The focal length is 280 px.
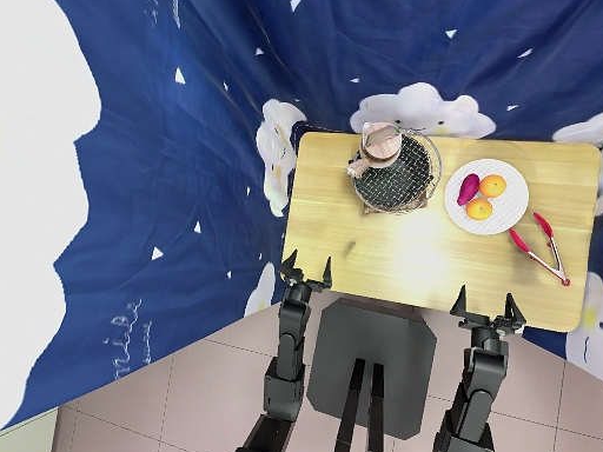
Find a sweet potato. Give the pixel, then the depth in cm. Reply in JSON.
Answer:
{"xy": [471, 181], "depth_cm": 86.5}

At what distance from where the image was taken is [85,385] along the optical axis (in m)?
0.389

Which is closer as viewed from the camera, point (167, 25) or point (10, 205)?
point (10, 205)

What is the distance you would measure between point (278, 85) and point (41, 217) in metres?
0.738

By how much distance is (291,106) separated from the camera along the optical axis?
3.338 ft

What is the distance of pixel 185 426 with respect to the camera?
1.943 m

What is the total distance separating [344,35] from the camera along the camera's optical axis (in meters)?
0.658

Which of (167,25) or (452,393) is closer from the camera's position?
(167,25)

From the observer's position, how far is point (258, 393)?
1.813m

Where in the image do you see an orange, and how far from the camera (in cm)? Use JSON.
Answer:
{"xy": [495, 181], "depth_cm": 84.0}

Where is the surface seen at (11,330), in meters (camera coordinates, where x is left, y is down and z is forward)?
(0.317, 0.116, 0.318)

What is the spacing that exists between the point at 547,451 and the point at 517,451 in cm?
14.1

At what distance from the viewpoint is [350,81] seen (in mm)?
802

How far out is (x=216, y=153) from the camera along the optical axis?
0.662 meters

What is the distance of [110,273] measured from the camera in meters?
0.417

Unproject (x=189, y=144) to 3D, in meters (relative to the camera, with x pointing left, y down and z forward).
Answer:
(0.215, -0.157, 0.563)

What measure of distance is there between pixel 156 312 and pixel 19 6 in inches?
17.01

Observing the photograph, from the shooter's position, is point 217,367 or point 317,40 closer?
point 317,40

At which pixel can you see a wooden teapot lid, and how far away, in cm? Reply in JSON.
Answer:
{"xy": [389, 138], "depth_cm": 72.4}

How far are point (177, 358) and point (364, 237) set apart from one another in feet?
5.864
